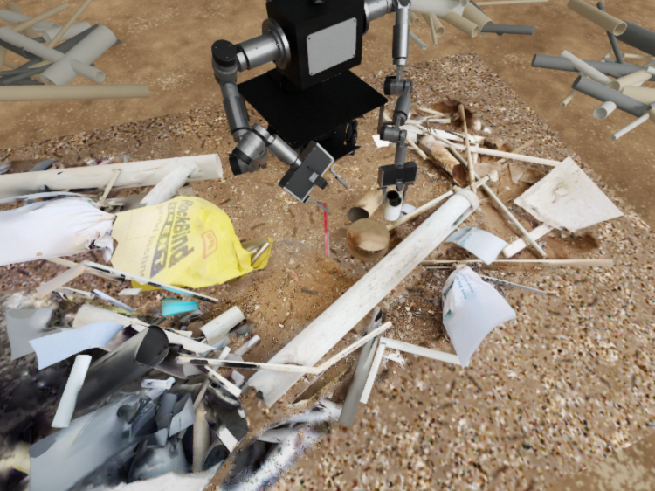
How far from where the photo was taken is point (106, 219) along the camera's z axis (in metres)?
1.38

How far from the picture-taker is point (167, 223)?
1.36m

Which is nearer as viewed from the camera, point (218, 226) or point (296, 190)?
point (296, 190)

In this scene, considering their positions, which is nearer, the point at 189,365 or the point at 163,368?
the point at 163,368

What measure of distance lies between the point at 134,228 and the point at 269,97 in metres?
0.78

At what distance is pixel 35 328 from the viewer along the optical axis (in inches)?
47.18

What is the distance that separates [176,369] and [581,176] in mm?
1946

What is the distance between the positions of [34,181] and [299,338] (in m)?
1.41

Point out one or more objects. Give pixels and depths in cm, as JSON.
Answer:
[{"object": "long thin pipe", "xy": [256, 365], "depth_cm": 113.1}, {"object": "large white pipe", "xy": [314, 348], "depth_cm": 119.4}, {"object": "white sack", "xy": [10, 235], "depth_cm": 139.0}, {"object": "yellow bag", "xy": [198, 231], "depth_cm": 136.7}]

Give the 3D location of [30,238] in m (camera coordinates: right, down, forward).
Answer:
(-1.090, -0.024, 1.352)

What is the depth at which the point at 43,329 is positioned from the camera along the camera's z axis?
1193 mm

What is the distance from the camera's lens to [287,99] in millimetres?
1547

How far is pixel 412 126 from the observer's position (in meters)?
1.90

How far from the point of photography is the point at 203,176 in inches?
66.70

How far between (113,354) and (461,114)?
76.01 inches

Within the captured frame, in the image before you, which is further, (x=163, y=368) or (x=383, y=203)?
(x=383, y=203)

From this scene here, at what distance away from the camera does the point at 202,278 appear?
4.451 feet

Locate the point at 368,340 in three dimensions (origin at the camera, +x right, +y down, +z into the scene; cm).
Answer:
(15.1, 34.0, 124.2)
